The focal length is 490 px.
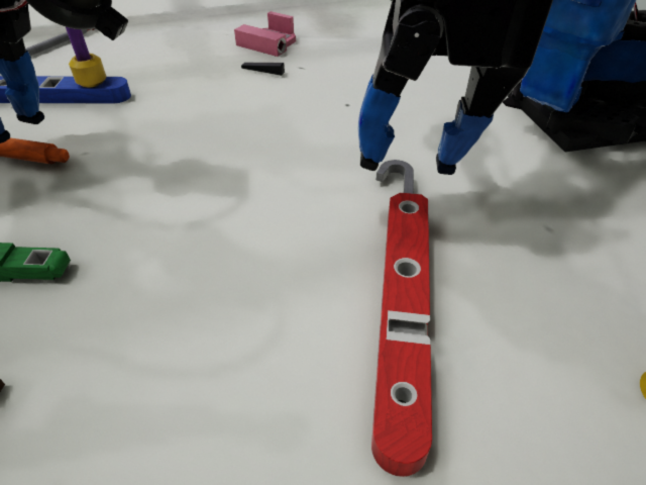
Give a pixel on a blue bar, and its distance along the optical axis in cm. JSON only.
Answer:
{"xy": [66, 89], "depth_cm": 41.8}

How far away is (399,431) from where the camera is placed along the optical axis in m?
0.201

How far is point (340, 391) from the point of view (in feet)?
0.755

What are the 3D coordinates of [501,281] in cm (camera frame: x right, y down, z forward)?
(10.2, 2.2, 27.9)

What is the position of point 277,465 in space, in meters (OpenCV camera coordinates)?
(-0.019, 0.094, 0.206)

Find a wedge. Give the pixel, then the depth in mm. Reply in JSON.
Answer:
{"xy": [270, 69], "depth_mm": 465}

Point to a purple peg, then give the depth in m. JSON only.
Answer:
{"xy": [80, 50], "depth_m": 0.401}

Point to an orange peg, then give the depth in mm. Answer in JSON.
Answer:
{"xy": [20, 151], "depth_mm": 355}

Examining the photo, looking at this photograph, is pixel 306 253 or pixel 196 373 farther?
pixel 306 253

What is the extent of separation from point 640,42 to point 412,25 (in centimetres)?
24.0

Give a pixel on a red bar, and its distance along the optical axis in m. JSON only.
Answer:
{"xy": [409, 253], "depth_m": 0.275}

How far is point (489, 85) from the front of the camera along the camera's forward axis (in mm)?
242

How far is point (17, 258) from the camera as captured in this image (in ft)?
0.901

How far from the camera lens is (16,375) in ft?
0.776

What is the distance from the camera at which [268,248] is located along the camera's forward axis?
0.299m

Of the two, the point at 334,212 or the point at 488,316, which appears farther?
the point at 334,212

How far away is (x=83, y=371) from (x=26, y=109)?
219 mm

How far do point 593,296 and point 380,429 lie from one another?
0.152 m

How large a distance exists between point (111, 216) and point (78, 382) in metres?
0.122

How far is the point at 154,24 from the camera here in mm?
561

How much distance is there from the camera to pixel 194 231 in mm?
310

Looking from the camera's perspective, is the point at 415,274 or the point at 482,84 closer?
the point at 482,84

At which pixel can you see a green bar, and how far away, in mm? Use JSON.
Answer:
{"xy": [51, 257], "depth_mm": 275}
